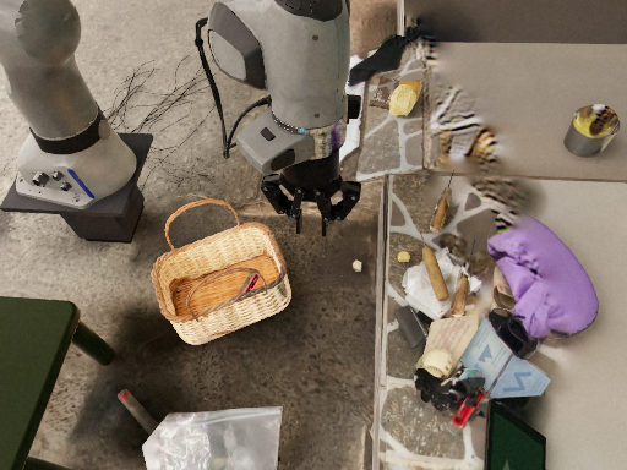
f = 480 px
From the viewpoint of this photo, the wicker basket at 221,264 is 98.8cm away.
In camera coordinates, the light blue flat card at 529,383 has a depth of 68.7cm.
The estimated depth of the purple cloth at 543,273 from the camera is 72.9cm.
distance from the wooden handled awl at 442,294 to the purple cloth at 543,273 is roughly 15.3cm
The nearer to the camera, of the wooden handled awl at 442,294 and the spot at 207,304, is the wooden handled awl at 442,294.
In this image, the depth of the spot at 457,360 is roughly 69.5cm.
